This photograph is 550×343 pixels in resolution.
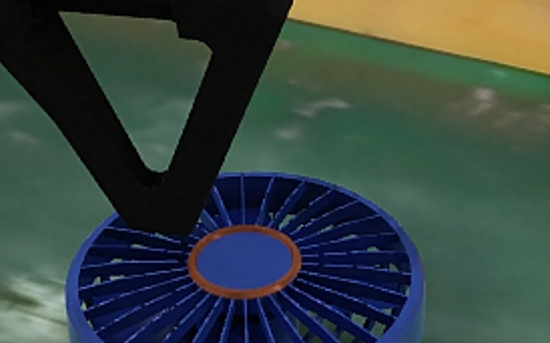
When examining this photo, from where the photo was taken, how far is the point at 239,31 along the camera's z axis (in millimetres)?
254

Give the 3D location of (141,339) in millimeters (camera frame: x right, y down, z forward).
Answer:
(-30, 38, 325)

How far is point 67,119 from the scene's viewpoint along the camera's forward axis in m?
0.29

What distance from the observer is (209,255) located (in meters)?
0.34

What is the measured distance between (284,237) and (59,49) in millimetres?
90

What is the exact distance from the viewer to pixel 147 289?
1.098ft

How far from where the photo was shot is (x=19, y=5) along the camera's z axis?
0.26m

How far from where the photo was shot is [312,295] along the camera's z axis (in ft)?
1.10

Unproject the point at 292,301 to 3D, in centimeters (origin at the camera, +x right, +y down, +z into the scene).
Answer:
(0.4, 3.0, 32.9)

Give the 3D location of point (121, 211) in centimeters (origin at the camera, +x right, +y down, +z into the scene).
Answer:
(-3.3, 0.8, 30.6)

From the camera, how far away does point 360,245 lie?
350 millimetres

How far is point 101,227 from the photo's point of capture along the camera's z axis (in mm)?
358

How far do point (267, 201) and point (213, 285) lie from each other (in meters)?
0.04

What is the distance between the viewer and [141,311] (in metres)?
0.33
